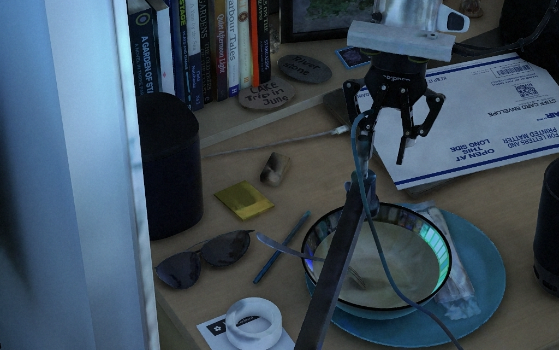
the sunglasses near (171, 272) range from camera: 1.89 m
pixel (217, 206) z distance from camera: 2.01 m
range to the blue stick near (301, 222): 1.98 m
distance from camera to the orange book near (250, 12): 2.09 m
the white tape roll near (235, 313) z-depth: 1.83 m
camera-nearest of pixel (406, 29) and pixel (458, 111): Pixel (406, 29)
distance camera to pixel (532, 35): 1.78 m
